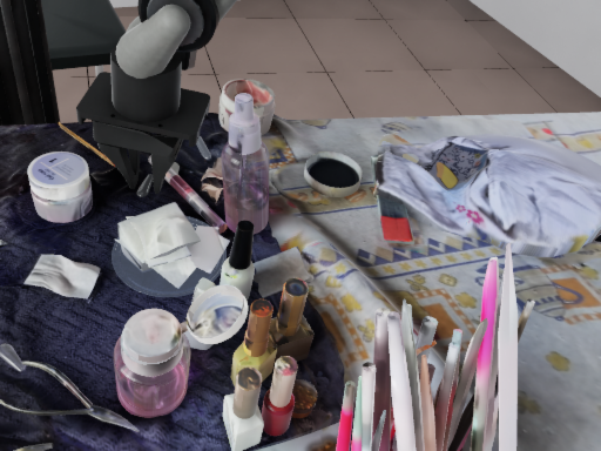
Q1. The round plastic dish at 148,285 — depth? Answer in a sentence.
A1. The round plastic dish at 148,285 has a depth from the camera of 49.7 cm.

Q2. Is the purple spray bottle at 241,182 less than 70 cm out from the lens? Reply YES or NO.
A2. YES.

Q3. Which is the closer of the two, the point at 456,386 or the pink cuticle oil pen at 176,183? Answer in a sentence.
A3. Of the point at 456,386 and the pink cuticle oil pen at 176,183, the one in front from the camera's view is the point at 456,386.

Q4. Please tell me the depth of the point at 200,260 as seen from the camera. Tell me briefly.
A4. The point at 200,260 is at a depth of 52.0 cm.

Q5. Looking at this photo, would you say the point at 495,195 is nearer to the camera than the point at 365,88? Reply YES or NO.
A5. YES.

